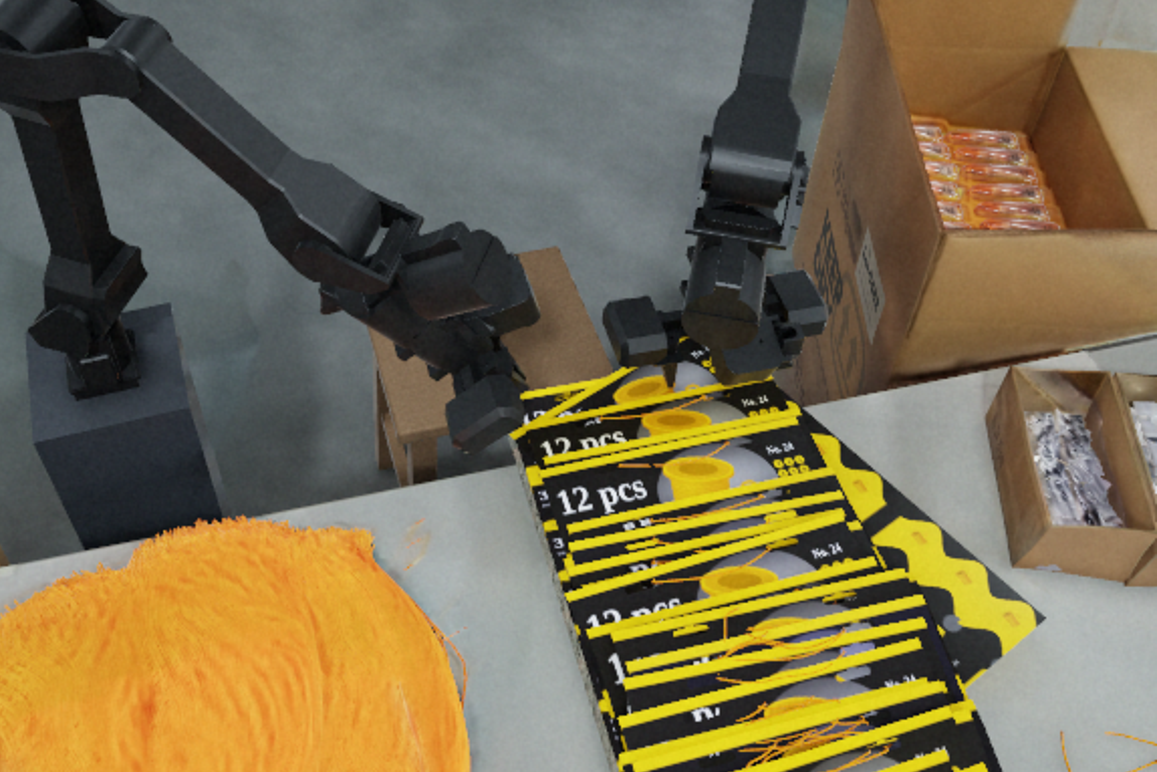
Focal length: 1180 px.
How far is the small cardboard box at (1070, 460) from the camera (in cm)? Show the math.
True size ≈ 18.1 cm
Edges: (1070, 371), (1070, 573)
Size in pixels = 573 − 371 = 202 px
Depth = focal length × true size / size in pixels = 1180 × 18.1 / 202 = 105.7 cm
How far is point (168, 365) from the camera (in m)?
1.13
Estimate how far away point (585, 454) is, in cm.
99.7
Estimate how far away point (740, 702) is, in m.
0.83
